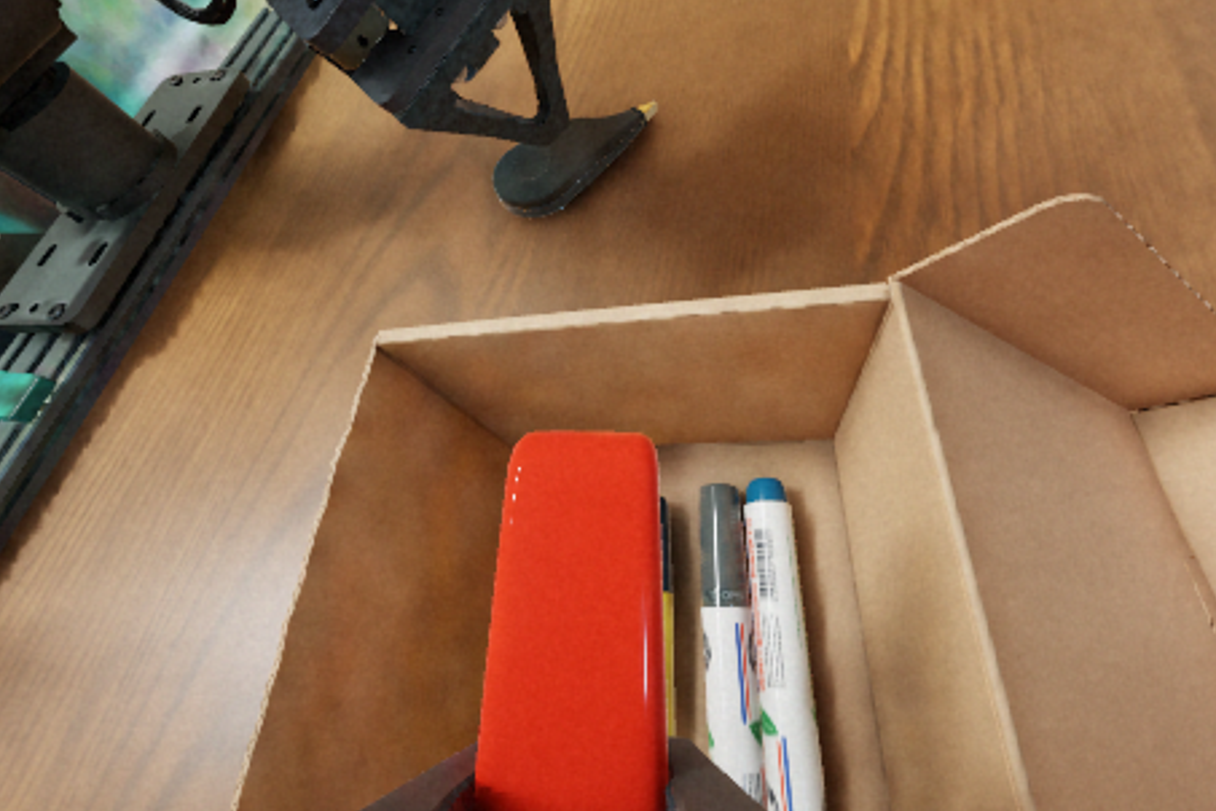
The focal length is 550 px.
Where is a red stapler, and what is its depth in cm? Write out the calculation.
Location: (562, 723)
Edges: (483, 703), (665, 703)
Span in the image = 665 - 483 = 182 px
Real span ≈ 2.0 cm
Depth = focal length * real span / span in the image = 550 * 2.0 / 182 = 6.0 cm
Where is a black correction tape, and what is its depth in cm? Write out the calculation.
Location: (573, 162)
Edges: (499, 196), (646, 122)
Span in the image = sqrt((646 - 499)^2 + (196 - 122)^2) = 165 px
Real span ≈ 9.1 cm
Depth = focal length * real span / span in the image = 550 * 9.1 / 165 = 30.3 cm
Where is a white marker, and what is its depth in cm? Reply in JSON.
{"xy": [774, 637], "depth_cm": 16.6}
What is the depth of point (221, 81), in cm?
36.5
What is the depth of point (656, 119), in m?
0.31
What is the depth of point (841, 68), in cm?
30.3
